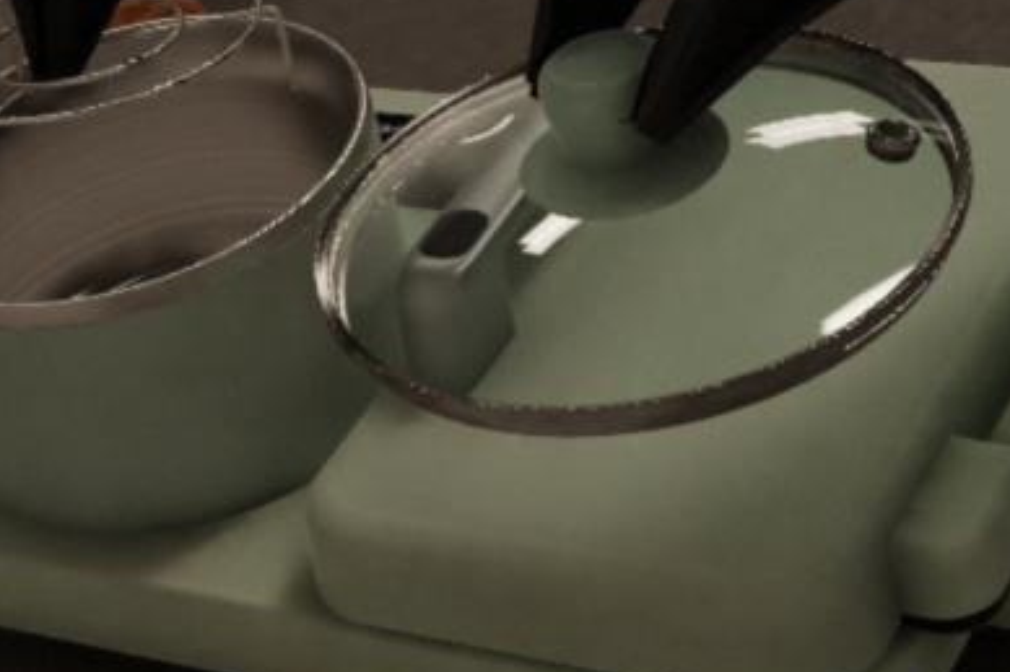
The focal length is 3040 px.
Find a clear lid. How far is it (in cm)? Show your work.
Pixel: (704, 240)
Endpoints: (317, 250), (968, 210)
Size in the image = sqrt((968 - 317)**2 + (250 - 210)**2) = 652 px
Real size ~ 15.6 cm
Distance from the camera = focal length * real size / size in the image = 3040 * 15.6 / 652 = 72.7 cm
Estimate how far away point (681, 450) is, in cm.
81.9
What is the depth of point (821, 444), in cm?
80.7
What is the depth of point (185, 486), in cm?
89.5
